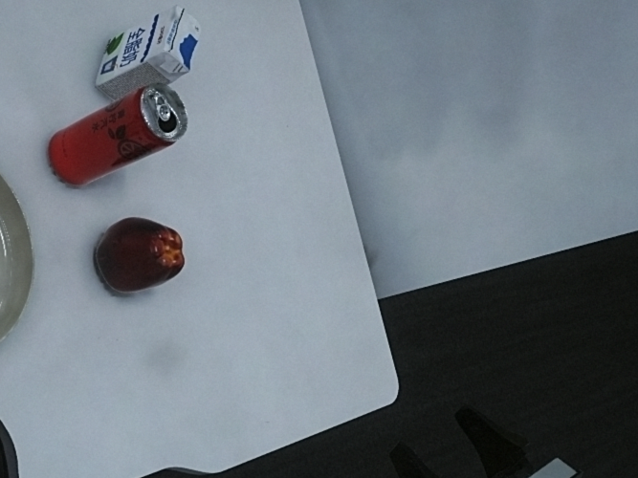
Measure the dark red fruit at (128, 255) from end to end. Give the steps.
Physical size: about 8.6 cm
Edge pixels: (97, 263), (182, 242)
Apparent size = sqrt((182 - 97)^2 + (263 - 242)^2) = 88 px
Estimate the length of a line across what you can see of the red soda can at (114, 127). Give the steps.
Physical size: about 5.6 cm
Edge pixels: (104, 107), (132, 163)
Apparent size = sqrt((132 - 104)^2 + (163 - 107)^2) = 63 px
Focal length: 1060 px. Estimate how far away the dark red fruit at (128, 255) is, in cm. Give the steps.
Depth = focal length * physical size / apparent size = 1060 * 8.6 / 88 = 103.6 cm
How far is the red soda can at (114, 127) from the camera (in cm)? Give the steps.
Depth = focal length * physical size / apparent size = 1060 * 5.6 / 63 = 94.2 cm
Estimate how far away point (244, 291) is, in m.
1.205
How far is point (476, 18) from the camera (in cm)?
124.9
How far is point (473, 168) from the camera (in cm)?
130.4
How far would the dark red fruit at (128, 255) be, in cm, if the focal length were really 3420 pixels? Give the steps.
Depth = focal length * physical size / apparent size = 3420 * 8.6 / 88 = 334.2 cm
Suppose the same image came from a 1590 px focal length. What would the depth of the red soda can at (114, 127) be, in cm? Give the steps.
Depth = focal length * physical size / apparent size = 1590 * 5.6 / 63 = 141.3 cm
